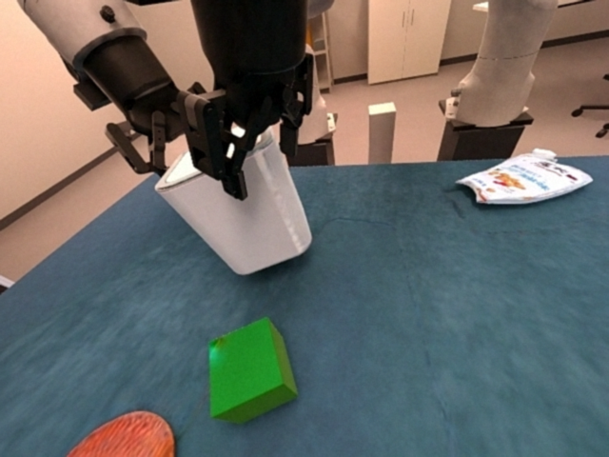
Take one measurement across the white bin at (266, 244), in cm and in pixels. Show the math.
True size ≈ 13.2 cm
Opposite edges: (203, 239), (294, 185)
Size in pixels = √((294 - 203)² + (239 - 185)²) = 106 px
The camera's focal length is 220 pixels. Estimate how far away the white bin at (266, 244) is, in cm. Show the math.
Depth = focal length · true size / size in pixels = 220 · 13.2 / 106 = 27.4 cm
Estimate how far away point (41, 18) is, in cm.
20.8
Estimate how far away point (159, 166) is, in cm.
28.5
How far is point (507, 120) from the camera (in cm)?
55.5
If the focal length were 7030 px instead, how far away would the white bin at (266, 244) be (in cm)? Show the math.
Depth = focal length · true size / size in pixels = 7030 · 13.2 / 106 = 875.4 cm
